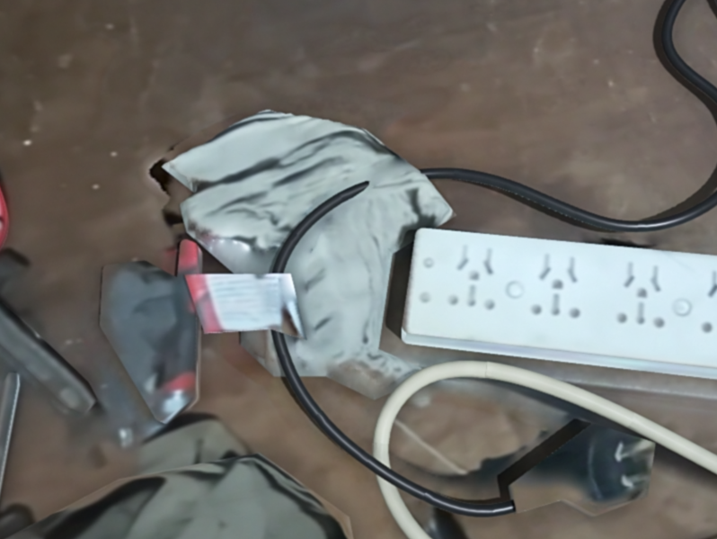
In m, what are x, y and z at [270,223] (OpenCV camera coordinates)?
(-0.050, -0.026, 0.514)

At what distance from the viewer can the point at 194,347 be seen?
49.6 centimetres

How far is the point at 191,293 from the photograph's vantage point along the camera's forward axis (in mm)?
492

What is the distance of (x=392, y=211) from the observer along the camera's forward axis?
514 millimetres

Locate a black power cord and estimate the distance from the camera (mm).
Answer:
[607,462], 466 mm

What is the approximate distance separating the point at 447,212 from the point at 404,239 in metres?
0.029

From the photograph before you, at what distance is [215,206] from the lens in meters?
0.519

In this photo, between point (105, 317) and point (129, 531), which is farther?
point (105, 317)

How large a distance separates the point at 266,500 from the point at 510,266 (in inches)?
6.96

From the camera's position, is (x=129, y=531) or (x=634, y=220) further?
(x=634, y=220)

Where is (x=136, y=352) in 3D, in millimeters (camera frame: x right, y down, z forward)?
(-122, 45, 497)

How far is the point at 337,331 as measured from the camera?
1.627 feet

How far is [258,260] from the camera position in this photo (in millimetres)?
510

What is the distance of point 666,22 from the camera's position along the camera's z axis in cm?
54.2

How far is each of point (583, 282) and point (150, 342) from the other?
0.775 ft

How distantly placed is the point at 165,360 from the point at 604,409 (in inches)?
9.22

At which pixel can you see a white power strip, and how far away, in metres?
(663, 335), 0.474 metres

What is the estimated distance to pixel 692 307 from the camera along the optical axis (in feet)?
1.565
